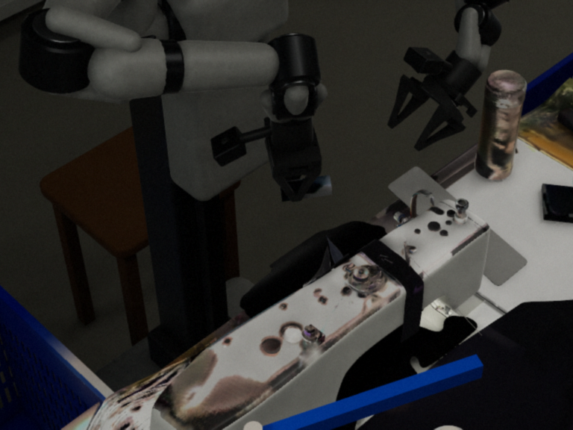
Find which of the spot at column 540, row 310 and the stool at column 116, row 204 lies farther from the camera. stool at column 116, row 204
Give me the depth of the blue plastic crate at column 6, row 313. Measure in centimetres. 222
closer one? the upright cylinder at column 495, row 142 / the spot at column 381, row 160 upright cylinder at column 495, row 142
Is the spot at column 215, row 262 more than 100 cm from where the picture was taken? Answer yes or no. Yes
